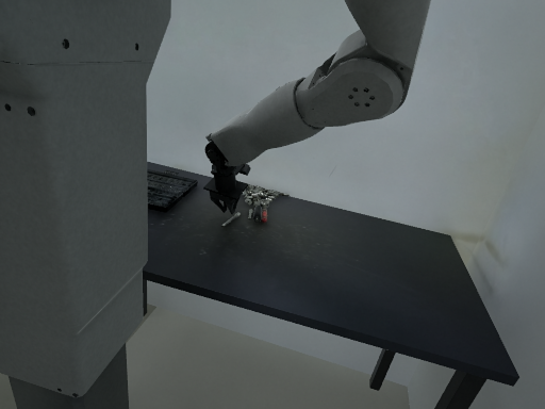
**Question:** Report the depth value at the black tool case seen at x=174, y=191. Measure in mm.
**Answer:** 1085 mm

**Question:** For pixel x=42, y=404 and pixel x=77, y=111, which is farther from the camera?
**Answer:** pixel x=42, y=404

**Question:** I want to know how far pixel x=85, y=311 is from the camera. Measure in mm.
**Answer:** 391 mm

